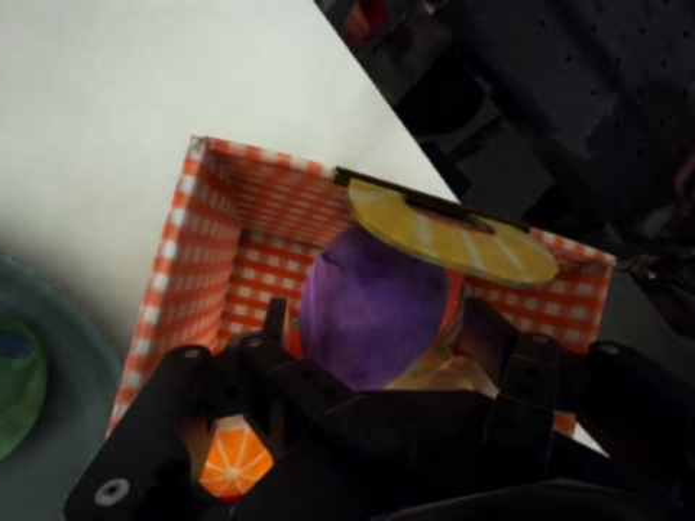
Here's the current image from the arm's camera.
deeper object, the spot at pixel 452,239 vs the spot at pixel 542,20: spot at pixel 542,20
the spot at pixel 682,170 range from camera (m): 0.268
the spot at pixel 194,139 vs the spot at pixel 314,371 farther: spot at pixel 194,139
